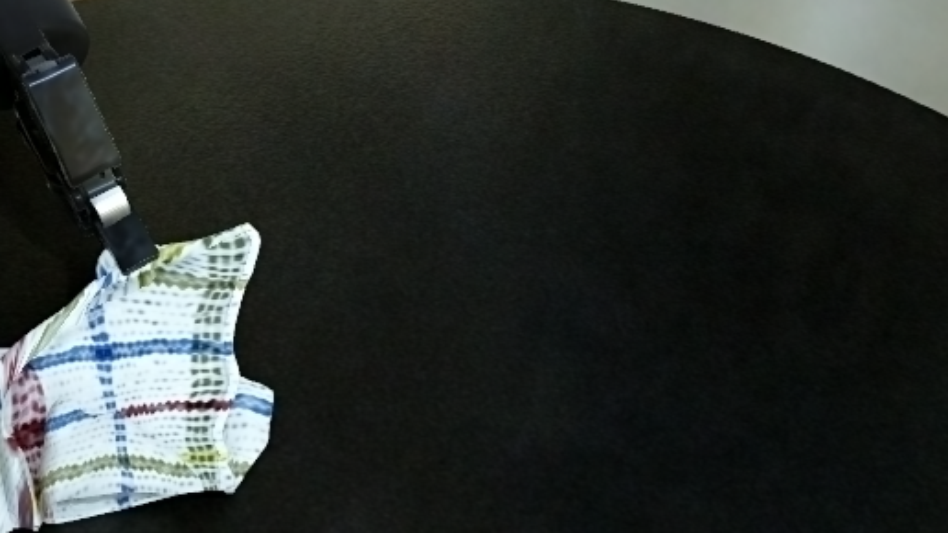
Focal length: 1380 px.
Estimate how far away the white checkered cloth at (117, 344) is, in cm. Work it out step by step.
True size ~ 12.1 cm
Edges: (100, 255), (147, 501)
Size in pixels = sqrt((147 - 100)**2 + (501 - 255)**2) = 250 px
Distance from the camera = focal length * true size / size in pixels = 1380 * 12.1 / 250 = 66.8 cm
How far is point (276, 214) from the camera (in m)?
0.814
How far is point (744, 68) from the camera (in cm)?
98.5
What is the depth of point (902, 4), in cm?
124.2
